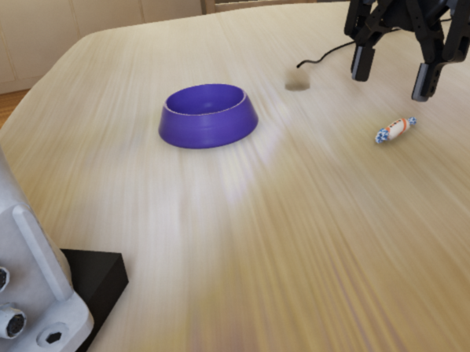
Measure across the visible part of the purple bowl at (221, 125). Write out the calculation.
Real span ≈ 11.1 cm
Edges: (159, 120), (255, 111)
Apparent span = √((255 - 159)² + (120 - 111)²) = 96 px
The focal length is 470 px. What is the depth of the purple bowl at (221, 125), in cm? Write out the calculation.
Distance = focal length × real span / apparent span = 470 × 11.1 / 96 = 54.3 cm
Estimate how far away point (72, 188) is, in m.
0.461
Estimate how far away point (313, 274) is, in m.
0.339
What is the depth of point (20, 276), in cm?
25.5
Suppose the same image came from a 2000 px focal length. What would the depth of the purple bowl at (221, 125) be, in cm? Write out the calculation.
Distance = focal length × real span / apparent span = 2000 × 11.1 / 96 = 231.2 cm
